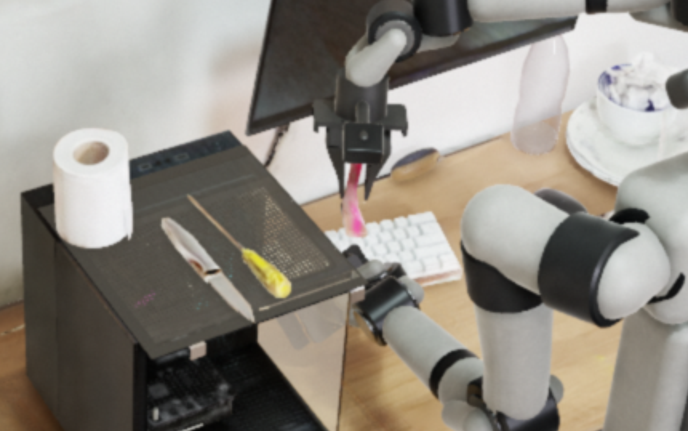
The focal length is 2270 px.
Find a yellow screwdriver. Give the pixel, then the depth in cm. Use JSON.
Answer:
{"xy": [279, 284], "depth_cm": 241.3}

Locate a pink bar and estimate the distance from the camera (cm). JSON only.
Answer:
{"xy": [354, 221], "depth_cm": 246.9}

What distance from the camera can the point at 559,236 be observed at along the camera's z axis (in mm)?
2095

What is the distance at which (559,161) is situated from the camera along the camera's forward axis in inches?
123.69

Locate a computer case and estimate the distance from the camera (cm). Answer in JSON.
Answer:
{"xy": [304, 257], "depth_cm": 248.6}

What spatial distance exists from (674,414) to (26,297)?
0.81 meters

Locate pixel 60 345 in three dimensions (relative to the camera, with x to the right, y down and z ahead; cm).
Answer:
(-32.3, 14.8, 257.7)

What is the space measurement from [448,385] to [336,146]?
0.931 feet

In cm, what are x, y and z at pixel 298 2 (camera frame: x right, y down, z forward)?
(-5.3, -24.5, 261.1)

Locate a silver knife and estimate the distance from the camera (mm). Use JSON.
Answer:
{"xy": [207, 271], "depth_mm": 2437}

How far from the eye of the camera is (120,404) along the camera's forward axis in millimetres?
2453

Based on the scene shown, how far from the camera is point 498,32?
2.88 m

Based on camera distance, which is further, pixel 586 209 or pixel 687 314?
pixel 586 209

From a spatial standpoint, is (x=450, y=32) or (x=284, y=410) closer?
(x=450, y=32)

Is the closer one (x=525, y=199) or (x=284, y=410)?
(x=525, y=199)

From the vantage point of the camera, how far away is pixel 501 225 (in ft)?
6.98

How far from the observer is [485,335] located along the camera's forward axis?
2.23 metres

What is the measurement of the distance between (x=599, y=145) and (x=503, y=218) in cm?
105.7

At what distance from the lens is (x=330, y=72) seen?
8.993ft

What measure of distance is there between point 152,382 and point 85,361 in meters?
0.12

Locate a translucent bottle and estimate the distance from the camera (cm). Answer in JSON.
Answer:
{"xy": [535, 109], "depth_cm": 309.7}

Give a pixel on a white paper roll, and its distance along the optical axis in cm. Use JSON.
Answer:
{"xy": [103, 204], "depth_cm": 243.9}

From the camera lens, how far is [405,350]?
2.51 m
